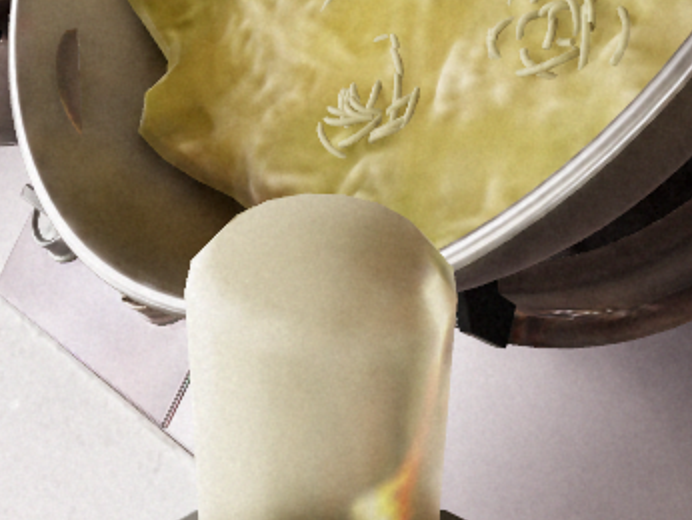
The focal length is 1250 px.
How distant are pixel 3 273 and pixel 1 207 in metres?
0.045

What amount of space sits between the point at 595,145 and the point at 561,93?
0.088m

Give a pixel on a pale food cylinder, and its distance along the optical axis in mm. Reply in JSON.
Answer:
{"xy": [333, 327], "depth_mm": 91}

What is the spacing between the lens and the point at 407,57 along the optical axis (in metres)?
0.398

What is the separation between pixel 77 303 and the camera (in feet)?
2.062

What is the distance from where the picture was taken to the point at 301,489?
0.097 meters

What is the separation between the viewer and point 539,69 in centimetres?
36.3

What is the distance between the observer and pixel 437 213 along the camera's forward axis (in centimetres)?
37.2

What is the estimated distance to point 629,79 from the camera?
1.152 feet

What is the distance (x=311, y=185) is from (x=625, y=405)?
0.132 meters

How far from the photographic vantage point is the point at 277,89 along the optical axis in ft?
1.402

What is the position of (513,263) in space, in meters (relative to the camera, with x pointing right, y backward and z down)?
(0.043, -0.324, 0.001)

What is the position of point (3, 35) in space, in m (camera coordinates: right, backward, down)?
(-0.203, -0.732, -0.133)

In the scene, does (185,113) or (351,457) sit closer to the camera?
(351,457)

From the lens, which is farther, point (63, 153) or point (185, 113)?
point (185, 113)

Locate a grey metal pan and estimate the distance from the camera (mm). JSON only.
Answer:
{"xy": [181, 1], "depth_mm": 464}

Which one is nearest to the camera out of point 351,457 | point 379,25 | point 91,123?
point 351,457

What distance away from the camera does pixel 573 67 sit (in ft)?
1.188

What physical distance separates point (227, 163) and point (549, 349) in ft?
0.441
